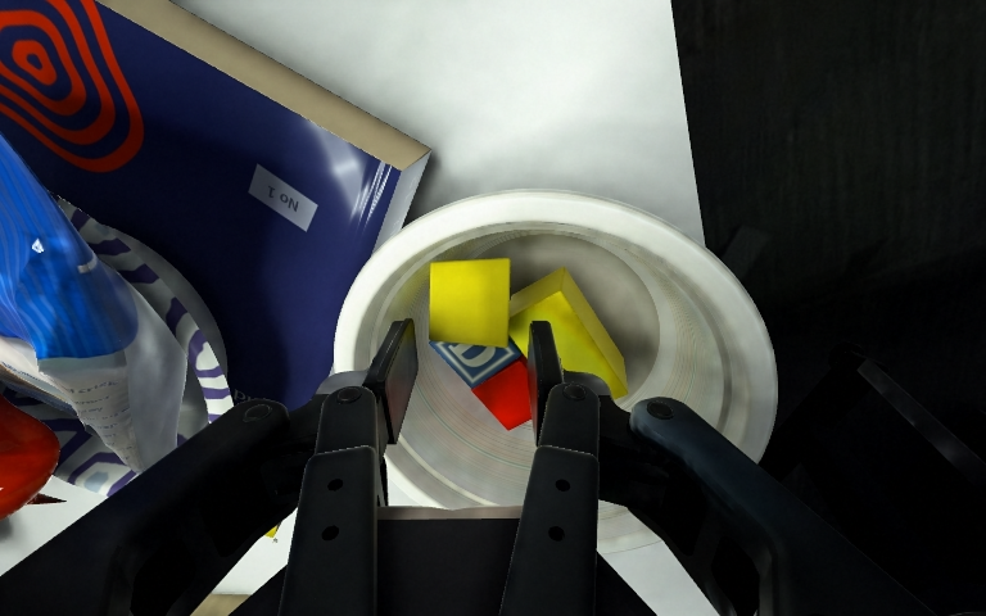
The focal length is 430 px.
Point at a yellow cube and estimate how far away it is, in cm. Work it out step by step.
Position in the image: (457, 309)
Edge pixels: (468, 343), (470, 259)
Size in the image = √((470 − 468)² + (343 − 259)²) = 84 px
True size ≈ 2.9 cm
Distance = focal length × true size / size in the image = 430 × 2.9 / 84 = 14.8 cm
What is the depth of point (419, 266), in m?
0.148
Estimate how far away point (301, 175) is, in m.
0.147
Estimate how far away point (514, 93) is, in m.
0.167
